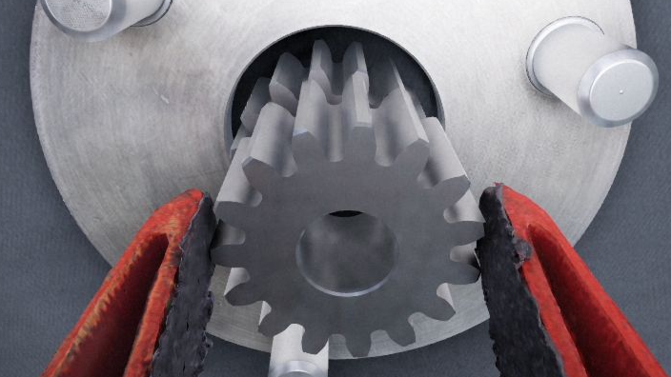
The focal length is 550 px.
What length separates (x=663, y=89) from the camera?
13.0 centimetres

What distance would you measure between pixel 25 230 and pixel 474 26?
0.126 metres

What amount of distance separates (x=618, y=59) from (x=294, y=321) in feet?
0.232

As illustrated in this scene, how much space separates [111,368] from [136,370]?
0.013m

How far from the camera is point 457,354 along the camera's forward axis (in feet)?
0.551

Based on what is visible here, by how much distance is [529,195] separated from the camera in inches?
5.28

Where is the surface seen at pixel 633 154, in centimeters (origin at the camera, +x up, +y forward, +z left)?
(0.9, 13.8, -7.5)

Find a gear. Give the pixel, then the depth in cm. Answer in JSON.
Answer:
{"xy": [323, 142], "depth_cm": 7.8}

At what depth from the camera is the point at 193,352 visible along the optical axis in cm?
7.6

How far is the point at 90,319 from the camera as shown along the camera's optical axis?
6.6 cm

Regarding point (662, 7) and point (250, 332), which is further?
point (250, 332)

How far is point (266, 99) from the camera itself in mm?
115

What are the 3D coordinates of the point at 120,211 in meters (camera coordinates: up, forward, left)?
(-0.006, 0.136, 0.053)

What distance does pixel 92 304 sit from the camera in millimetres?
68

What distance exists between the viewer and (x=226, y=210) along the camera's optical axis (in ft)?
0.262

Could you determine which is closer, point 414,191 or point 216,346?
point 414,191

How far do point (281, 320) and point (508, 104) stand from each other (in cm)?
7.2
